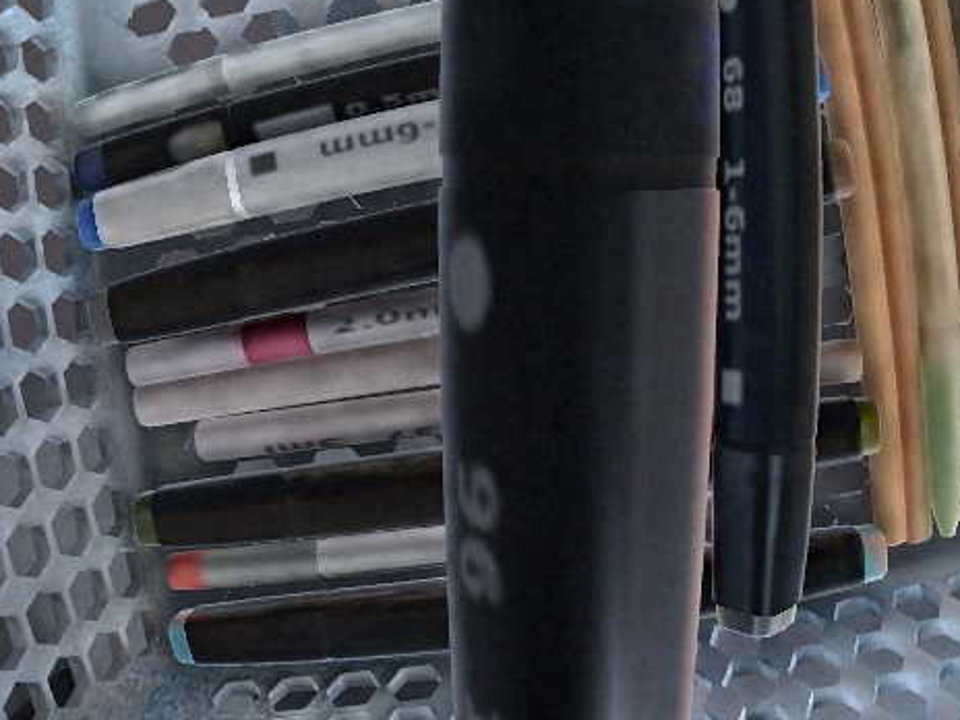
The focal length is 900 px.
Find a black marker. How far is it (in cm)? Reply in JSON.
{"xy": [557, 392], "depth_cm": 4.9}
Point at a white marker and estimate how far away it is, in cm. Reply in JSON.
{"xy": [373, 164], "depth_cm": 16.0}
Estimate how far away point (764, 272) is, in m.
0.144
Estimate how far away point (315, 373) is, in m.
0.170
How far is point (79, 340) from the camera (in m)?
0.166
